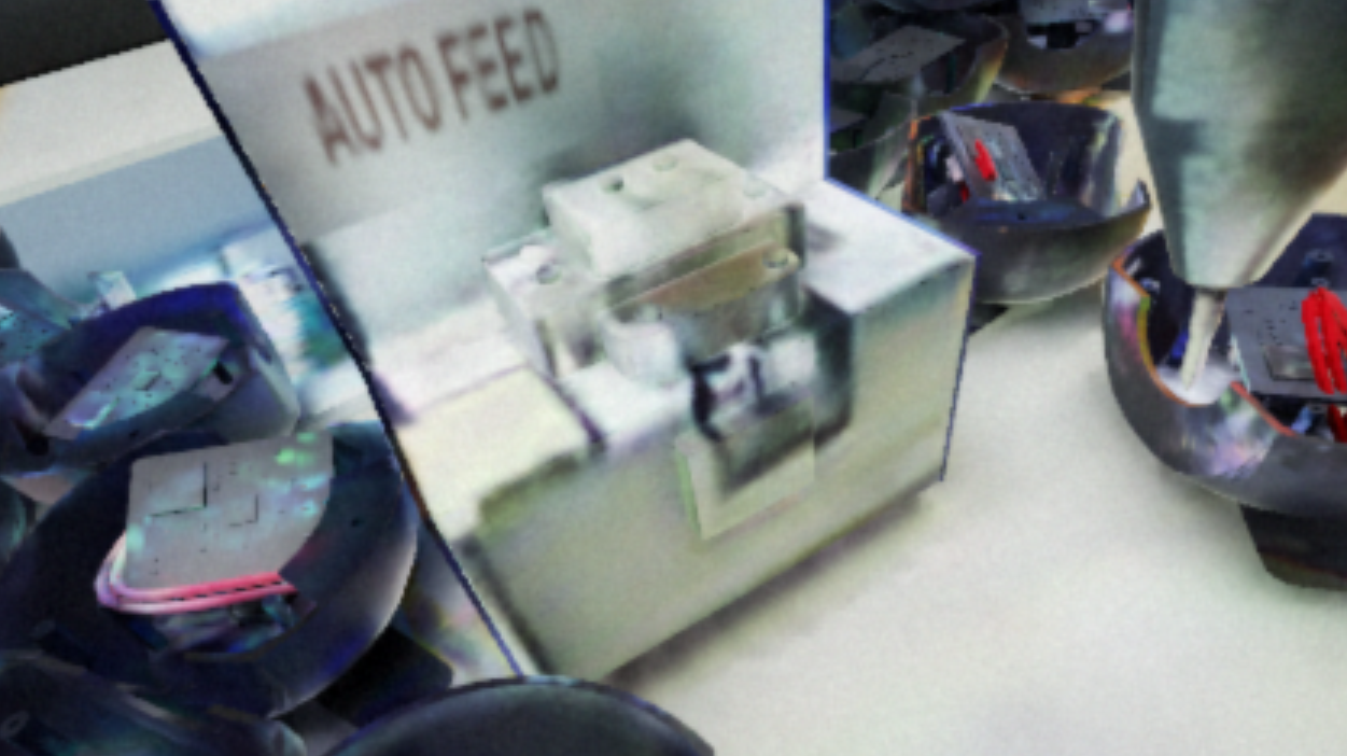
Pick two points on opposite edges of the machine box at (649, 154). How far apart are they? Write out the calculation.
Actual size: about 12.4 cm
Opposite edges: (332, 323), (829, 60)
Apparent size = sqrt((829 - 332)^2 + (323 - 60)^2) = 562 px
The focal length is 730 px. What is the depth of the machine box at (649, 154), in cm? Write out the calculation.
Distance from the camera = focal length * actual size / apparent size = 730 * 12.4 / 562 = 16.1 cm
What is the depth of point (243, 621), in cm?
20.3
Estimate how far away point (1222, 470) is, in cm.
17.6
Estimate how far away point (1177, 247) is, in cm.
10.7
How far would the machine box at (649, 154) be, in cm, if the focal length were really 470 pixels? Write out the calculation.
Distance from the camera = focal length * actual size / apparent size = 470 * 12.4 / 562 = 10.4 cm
